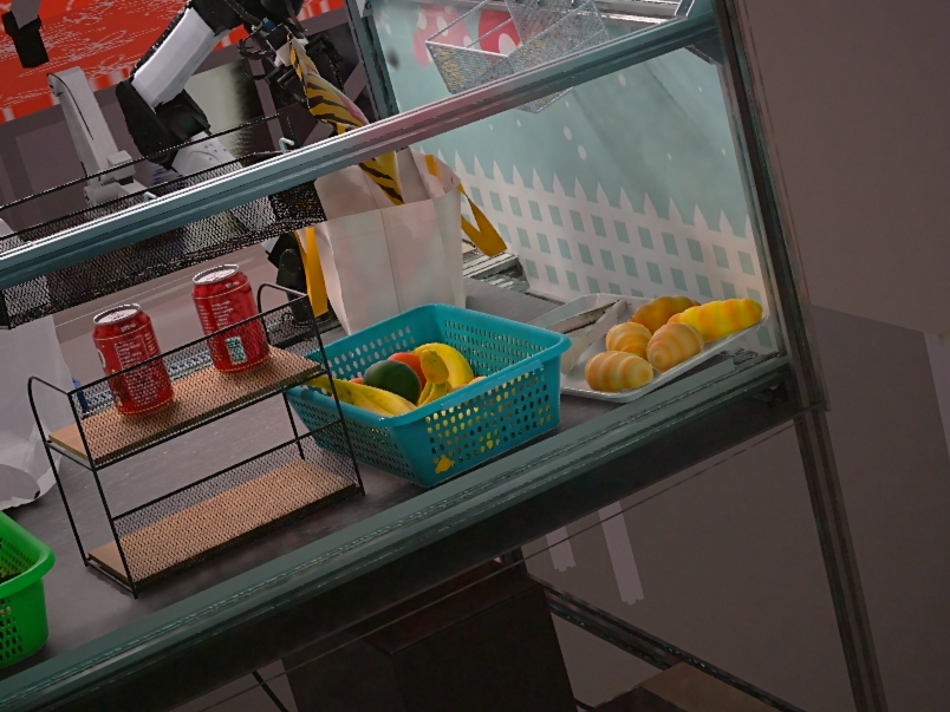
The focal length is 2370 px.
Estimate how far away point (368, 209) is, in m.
3.320
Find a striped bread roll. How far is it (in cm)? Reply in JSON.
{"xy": [622, 377], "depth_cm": 278.9}
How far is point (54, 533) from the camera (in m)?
2.873
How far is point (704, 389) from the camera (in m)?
2.858
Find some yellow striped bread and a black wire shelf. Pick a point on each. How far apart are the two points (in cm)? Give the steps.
Yellow striped bread: at (707, 320), depth ~ 289.9 cm
Black wire shelf: at (256, 504), depth ~ 274.5 cm
Gap in the image plane ~ 57.1 cm
Depth gap = 289.9 - 274.5 = 15.4 cm
Total distance = sqrt(gap in the image plane**2 + depth gap**2) = sqrt(57.1**2 + 15.4**2) = 59.1 cm
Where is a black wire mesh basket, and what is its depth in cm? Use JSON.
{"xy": [209, 250], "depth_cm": 259.2}
